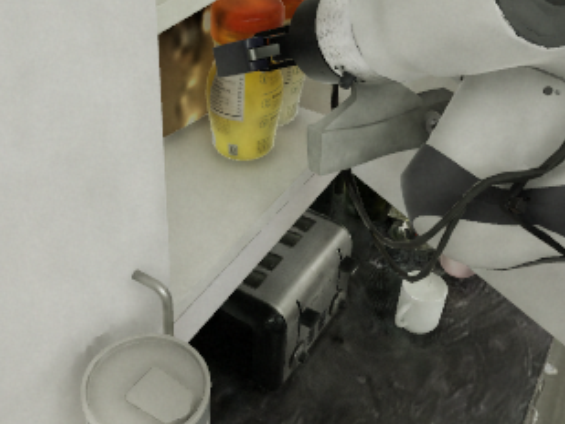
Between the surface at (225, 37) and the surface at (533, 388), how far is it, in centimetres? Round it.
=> The surface at (225, 37) lies at a distance from the surface at (533, 388) of about 85 cm.
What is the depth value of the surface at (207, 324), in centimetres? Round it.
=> From the lens, the surface at (207, 324) is about 113 cm away.
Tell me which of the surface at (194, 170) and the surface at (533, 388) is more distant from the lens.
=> Of the two, the surface at (194, 170) and the surface at (533, 388), the farther is the surface at (533, 388).
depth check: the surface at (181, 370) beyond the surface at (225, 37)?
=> No
